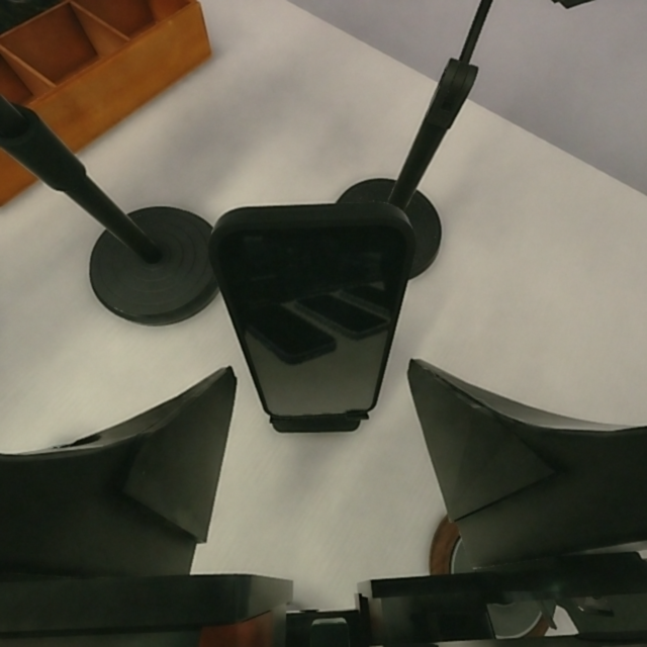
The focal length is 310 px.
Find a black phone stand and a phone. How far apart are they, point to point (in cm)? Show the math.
Black phone stand: pixel (422, 215), depth ~ 29.7 cm
Phone: pixel (295, 315), depth ~ 13.5 cm
Gap across the image ~ 14.8 cm
Depth gap = 29.7 - 13.5 = 16.2 cm
Distance = sqrt(gap across the image**2 + depth gap**2) = sqrt(14.8**2 + 16.2**2) = 21.9 cm
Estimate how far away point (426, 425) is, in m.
0.130
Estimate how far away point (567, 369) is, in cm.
28.2
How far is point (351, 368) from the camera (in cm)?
17.0
